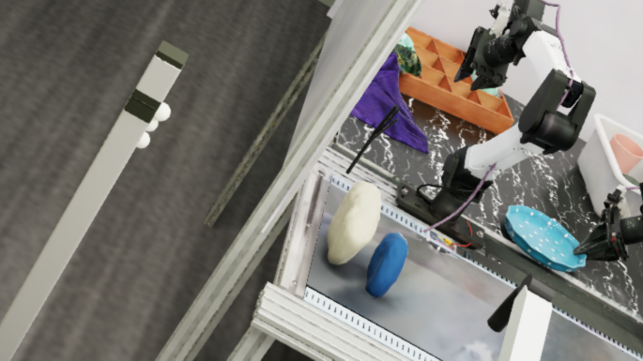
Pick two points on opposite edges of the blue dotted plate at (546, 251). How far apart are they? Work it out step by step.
Actual span ≈ 19.2 cm
Edges: (506, 214), (583, 266)
Apparent span = sqrt((583 - 506)^2 + (266 - 214)^2) = 93 px
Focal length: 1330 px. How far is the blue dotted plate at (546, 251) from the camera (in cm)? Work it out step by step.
Distance = focal length * actual span / apparent span = 1330 * 19.2 / 93 = 274.6 cm
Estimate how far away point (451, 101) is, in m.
3.060
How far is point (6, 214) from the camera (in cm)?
319.8
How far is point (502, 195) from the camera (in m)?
2.888
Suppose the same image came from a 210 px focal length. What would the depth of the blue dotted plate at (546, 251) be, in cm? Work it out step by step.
Distance = focal length * actual span / apparent span = 210 * 19.2 / 93 = 43.4 cm
